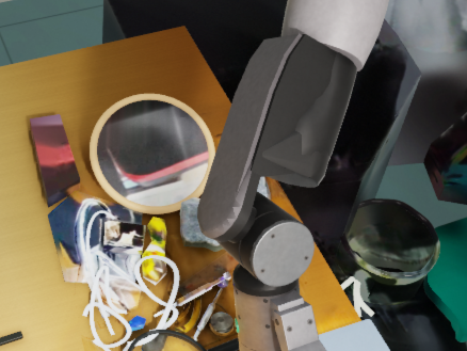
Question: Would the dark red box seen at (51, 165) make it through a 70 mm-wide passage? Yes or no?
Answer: yes

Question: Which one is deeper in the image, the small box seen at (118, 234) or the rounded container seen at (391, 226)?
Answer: the rounded container

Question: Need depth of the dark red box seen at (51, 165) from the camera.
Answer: about 1170 mm

